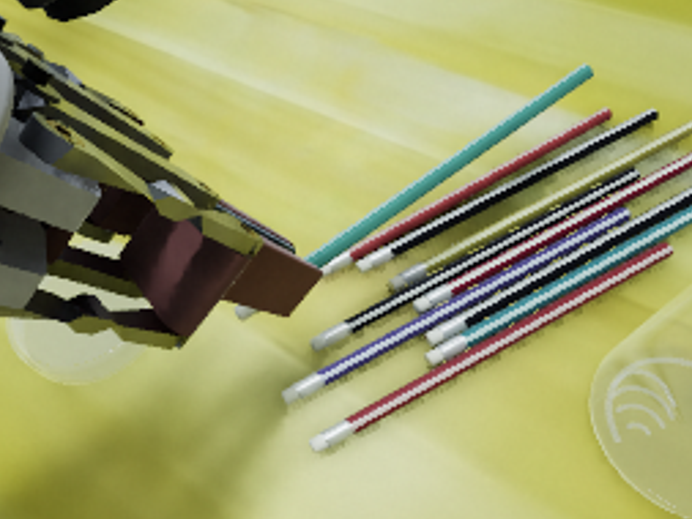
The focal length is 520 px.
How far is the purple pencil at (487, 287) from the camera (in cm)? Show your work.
True size ≈ 18.1 cm
Endpoints: (284, 398), (628, 211)
Apparent size = sqrt((628 - 284)^2 + (398 - 211)^2) = 392 px
Depth = focal length * true size / apparent size = 520 * 18.1 / 392 = 24.0 cm
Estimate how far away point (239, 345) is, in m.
0.236
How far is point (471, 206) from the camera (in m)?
0.252
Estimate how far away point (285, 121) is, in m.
0.307
